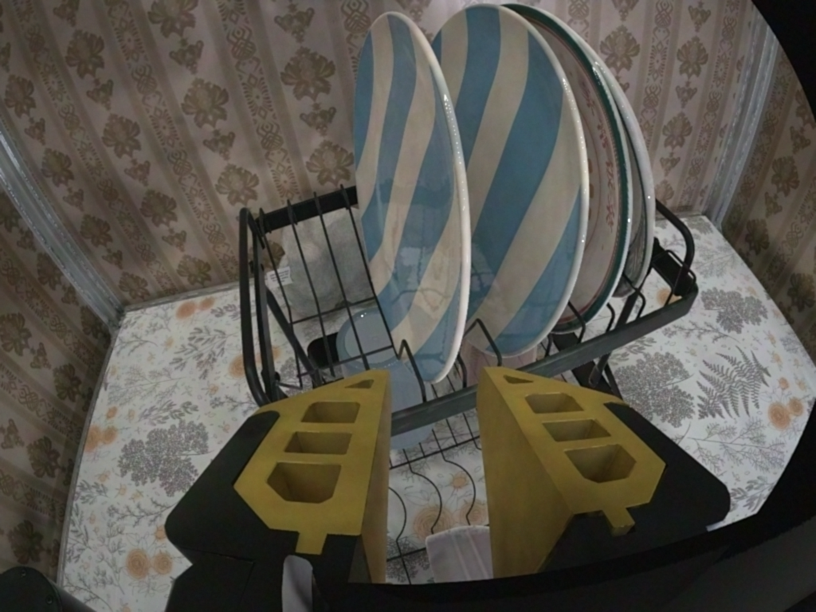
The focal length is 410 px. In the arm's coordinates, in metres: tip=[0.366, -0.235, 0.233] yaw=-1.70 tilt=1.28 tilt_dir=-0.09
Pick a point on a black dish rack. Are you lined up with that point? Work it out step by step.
Black dish rack: pixel (416, 418)
Where the gripper would land if lowered straight down: (454, 543)
Gap right in the picture ≈ -0.014 m
Gap up in the picture ≈ 0.028 m
Picture right, in the arm's axes = (cos(yaw), sin(yaw)) = (cos(-1.70), sin(-1.70)) = (-0.129, -0.992)
Picture up, in the arm's axes = (-sin(yaw), cos(yaw)) = (0.992, -0.129)
Move = gap right × picture right + gap up × picture up = -0.014 × (-0.129, -0.992) + 0.028 × (0.992, -0.129) = (0.030, 0.010) m
Target = tip + move = (0.366, -0.235) + (0.030, 0.010) = (0.396, -0.225) m
Length of the move = √(0.030² + 0.010²) = 0.032 m
Lined up (within 0.02 m)? 0.032 ≥ 0.02, so no
